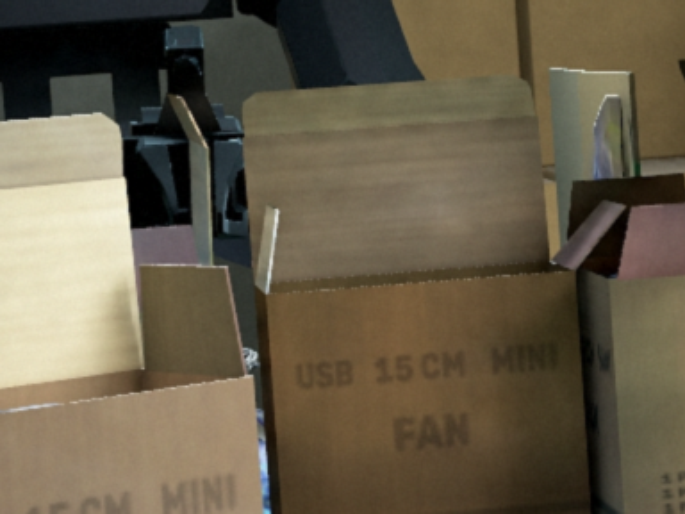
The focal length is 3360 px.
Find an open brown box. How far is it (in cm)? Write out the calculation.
Position in the image: (380, 372)
Edges: (257, 313), (575, 292)
Span in pixels = √((575 − 257)² + (313 − 292)²) = 319 px
True span ≈ 19.8 cm
Depth = focal length × true span ÷ span in pixels = 3360 × 19.8 ÷ 319 = 208.6 cm
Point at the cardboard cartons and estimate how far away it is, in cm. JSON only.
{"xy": [616, 132], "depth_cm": 232.6}
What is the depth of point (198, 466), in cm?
156.4
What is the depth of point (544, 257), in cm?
218.1
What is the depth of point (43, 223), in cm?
162.3
